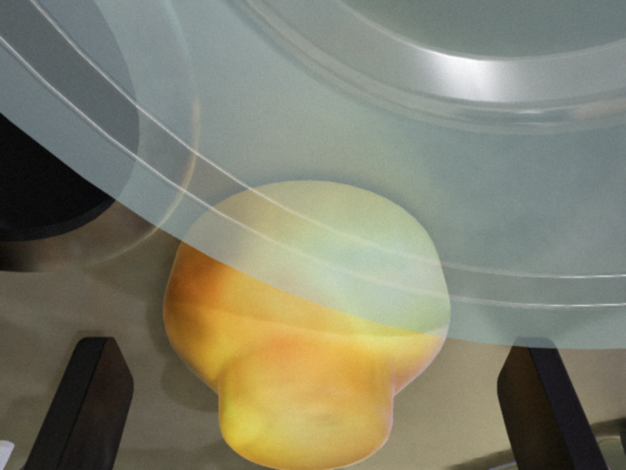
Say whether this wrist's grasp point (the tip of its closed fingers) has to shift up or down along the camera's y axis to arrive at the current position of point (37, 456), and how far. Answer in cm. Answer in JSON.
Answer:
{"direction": "down", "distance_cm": 1.8}

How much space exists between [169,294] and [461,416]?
12.5 cm

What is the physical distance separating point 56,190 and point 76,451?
0.07 meters

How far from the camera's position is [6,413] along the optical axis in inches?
6.92

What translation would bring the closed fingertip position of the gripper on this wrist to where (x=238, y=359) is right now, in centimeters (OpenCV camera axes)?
(-1.6, 0.5, -2.4)

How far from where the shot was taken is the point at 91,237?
11.7 cm

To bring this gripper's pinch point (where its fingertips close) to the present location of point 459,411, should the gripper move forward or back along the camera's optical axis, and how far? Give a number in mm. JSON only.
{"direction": "forward", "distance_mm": 56}

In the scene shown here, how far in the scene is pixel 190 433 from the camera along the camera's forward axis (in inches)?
7.35

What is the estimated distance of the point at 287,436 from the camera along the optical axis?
3.73 inches

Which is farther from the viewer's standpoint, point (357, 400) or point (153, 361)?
point (153, 361)

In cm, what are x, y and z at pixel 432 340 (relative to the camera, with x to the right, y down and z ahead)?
(2.7, 2.4, 10.8)

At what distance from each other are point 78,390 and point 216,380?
27mm

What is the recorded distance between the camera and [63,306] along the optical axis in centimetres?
13.6

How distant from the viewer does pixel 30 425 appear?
0.18m

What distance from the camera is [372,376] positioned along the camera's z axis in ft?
0.30

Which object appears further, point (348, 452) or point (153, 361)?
point (153, 361)

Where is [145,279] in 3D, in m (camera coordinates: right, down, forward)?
(-0.045, 0.012, 0.128)

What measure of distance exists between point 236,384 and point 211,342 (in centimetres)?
1.2

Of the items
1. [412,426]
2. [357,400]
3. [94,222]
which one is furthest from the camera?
[412,426]

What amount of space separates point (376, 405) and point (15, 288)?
0.10m

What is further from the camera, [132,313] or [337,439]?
[132,313]

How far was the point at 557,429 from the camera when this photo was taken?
8.5cm

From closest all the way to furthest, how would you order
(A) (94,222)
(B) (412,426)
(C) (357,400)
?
1. (C) (357,400)
2. (A) (94,222)
3. (B) (412,426)

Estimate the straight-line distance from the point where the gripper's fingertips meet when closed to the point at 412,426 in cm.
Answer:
9.1

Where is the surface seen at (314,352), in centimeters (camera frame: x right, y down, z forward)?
(0.0, 2.2, 9.0)

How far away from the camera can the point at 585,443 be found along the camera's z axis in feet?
0.27

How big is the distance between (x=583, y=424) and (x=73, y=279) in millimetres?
122
